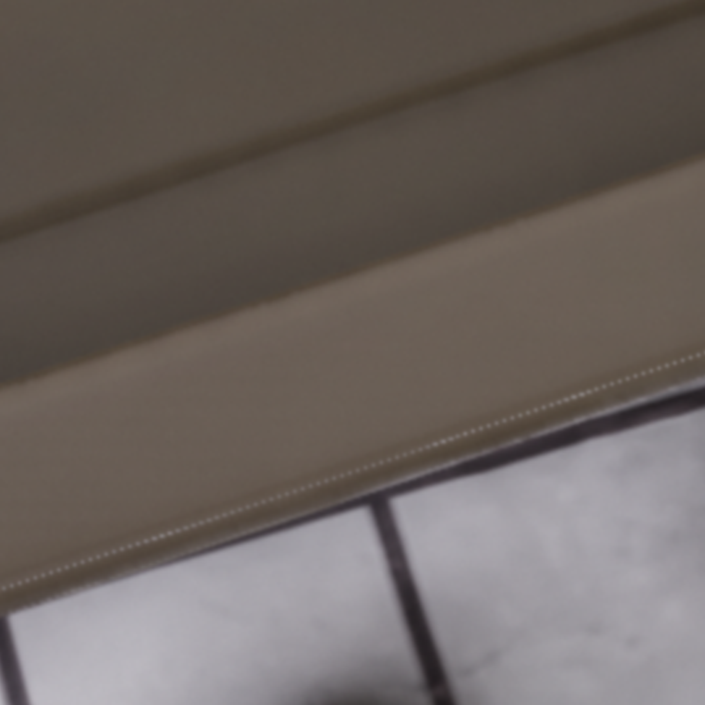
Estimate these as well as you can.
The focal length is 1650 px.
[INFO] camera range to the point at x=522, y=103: 21.6 cm
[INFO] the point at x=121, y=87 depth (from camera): 21.5 cm
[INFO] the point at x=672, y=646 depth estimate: 19.6 cm
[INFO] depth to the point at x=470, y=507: 20.1 cm
